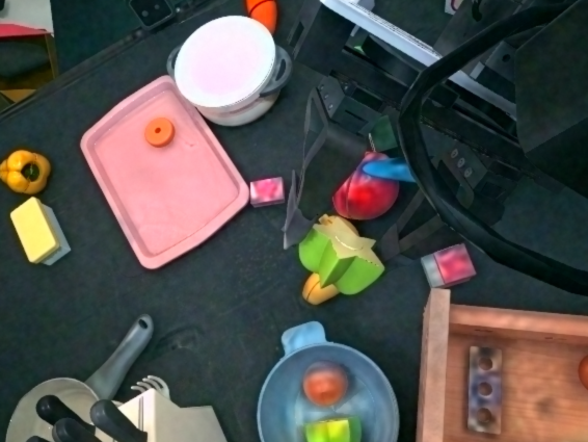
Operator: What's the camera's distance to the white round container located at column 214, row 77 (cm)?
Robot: About 52.5 centimeters.
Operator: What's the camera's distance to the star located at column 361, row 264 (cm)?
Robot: About 25.4 centimeters.
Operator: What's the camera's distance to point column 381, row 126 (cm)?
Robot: About 47.2 centimeters.
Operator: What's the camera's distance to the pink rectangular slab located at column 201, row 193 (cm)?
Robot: About 53.6 centimeters.
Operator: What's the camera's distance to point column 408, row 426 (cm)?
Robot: About 40.9 centimeters.
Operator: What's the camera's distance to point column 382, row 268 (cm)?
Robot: About 25.4 centimeters.
